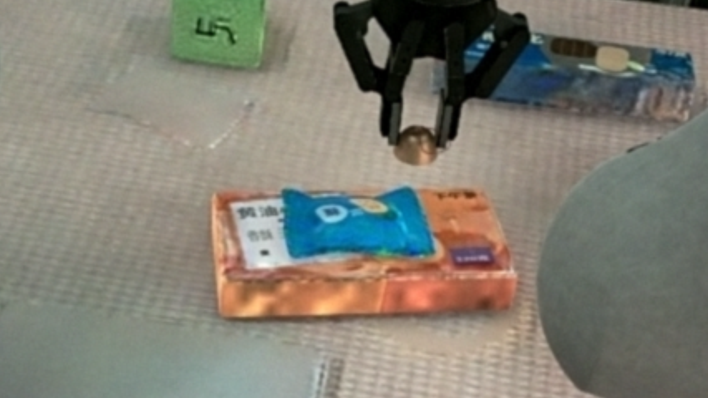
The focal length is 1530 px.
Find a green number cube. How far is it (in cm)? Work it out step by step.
Position in the image: (219, 9)
Opposite edges: (172, 0), (264, 10)
Apparent size = √((264 - 172)² + (10 - 0)²) = 93 px
Real size ≈ 7.5 cm
Distance from the camera = focal length · real size / apparent size = 1530 · 7.5 / 93 = 123.4 cm
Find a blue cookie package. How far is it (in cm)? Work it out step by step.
Position in the image: (654, 82)
Opposite edges: (589, 112), (598, 41)
Apparent size = √((598 - 589)² + (112 - 41)²) = 72 px
Real size ≈ 6.2 cm
Distance from the camera = focal length · real size / apparent size = 1530 · 6.2 / 72 = 131.8 cm
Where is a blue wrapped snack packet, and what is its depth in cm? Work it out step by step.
Position in the image: (322, 231)
Opposite edges: (283, 224), (427, 221)
Apparent size = √((427 - 283)² + (224 - 221)²) = 144 px
Real size ≈ 10.3 cm
Distance from the camera = focal length · real size / apparent size = 1530 · 10.3 / 144 = 109.4 cm
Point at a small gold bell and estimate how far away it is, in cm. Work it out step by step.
Position in the image: (410, 145)
Opposite edges: (394, 145), (436, 145)
Apparent size = 436 - 394 = 42 px
Real size ≈ 2.9 cm
Distance from the camera = focal length · real size / apparent size = 1530 · 2.9 / 42 = 105.6 cm
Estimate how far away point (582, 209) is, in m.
0.58
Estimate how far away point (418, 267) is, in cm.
106.1
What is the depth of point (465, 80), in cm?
104.0
